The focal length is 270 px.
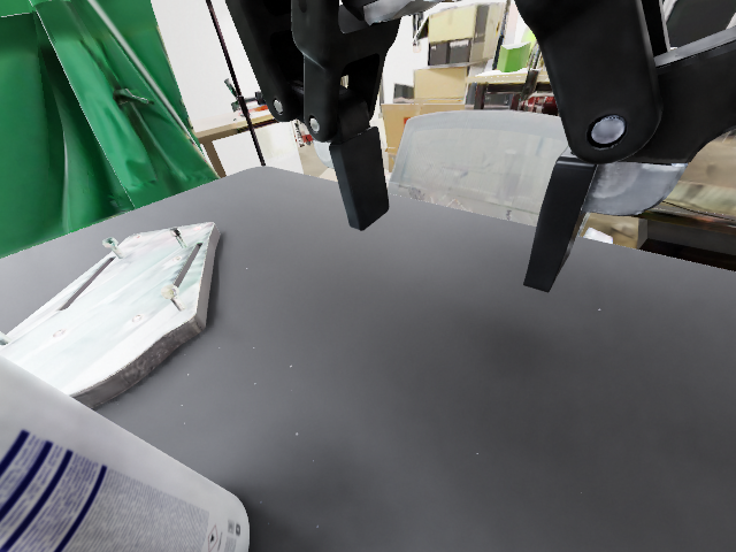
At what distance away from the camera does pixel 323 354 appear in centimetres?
23.6

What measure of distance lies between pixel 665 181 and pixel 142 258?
45.8cm

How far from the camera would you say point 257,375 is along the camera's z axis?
0.742ft

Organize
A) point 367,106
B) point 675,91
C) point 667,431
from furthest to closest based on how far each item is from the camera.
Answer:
point 667,431 > point 367,106 > point 675,91

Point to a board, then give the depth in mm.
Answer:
(117,350), 233 mm

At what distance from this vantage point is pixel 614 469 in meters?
0.156

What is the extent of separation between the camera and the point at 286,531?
0.489ft

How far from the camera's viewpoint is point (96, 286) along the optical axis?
308 millimetres

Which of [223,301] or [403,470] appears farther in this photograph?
[223,301]

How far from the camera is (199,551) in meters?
0.109

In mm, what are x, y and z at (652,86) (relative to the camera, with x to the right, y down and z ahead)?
(43, -28, 41)

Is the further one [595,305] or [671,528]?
[595,305]

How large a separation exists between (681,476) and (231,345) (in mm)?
324

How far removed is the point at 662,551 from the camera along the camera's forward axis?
5.14 inches

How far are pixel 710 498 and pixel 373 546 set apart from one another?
0.181 meters

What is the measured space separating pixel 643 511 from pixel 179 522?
0.726 feet

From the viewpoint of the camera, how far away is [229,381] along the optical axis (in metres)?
0.225

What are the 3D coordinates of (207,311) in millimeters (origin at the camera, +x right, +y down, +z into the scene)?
(-175, 38, 293)
